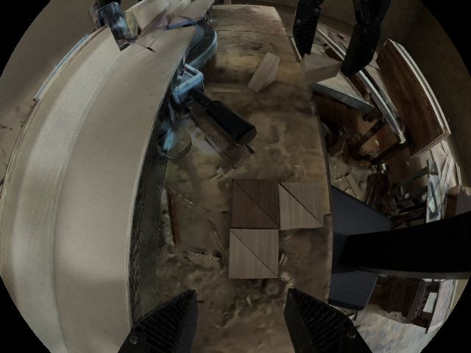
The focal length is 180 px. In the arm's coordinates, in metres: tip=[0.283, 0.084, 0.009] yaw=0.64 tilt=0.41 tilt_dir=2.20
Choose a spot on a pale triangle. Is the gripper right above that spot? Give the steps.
Pale triangle: at (269, 68)
Going straight down, the gripper lands at: (239, 274)
Offset right in the picture: about 0.053 m
Offset up in the picture: about 0.285 m
Picture right, in the arm's axes = (cos(yaw), sin(yaw)) = (cos(0.64), sin(0.64)) = (0.802, 0.597)
Picture up, in the arm's axes = (-sin(yaw), cos(yaw)) = (-0.597, 0.802)
Move = offset right * picture right + offset up * picture up = 0.053 * (0.802, 0.597) + 0.285 * (-0.597, 0.802) = (-0.128, 0.260) m
Goal = tip + move = (0.283, 0.084) + (-0.128, 0.260) = (0.155, 0.344) m
Distance to move = sqrt((-0.128)^2 + 0.260^2) = 0.290 m
Lined up (within 0.02 m)? 0.290 >= 0.02, so no
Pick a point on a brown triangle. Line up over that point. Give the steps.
Brown triangle: at (250, 212)
Going straight down, the gripper lands at: (239, 274)
Offset right in the picture: about 0.012 m
Offset up in the picture: about 0.068 m
Picture right, in the arm's axes = (cos(yaw), sin(yaw)) = (cos(0.64), sin(0.64)) = (0.802, 0.597)
Picture up, in the arm's axes = (-sin(yaw), cos(yaw)) = (-0.597, 0.802)
Move = offset right * picture right + offset up * picture up = 0.012 * (0.802, 0.597) + 0.068 * (-0.597, 0.802) = (-0.031, 0.062) m
Goal = tip + move = (0.283, 0.084) + (-0.031, 0.062) = (0.252, 0.146) m
Distance to move = sqrt((-0.031)^2 + 0.062^2) = 0.069 m
Lined up before the move (within 0.02 m)? 0.069 >= 0.02, so no
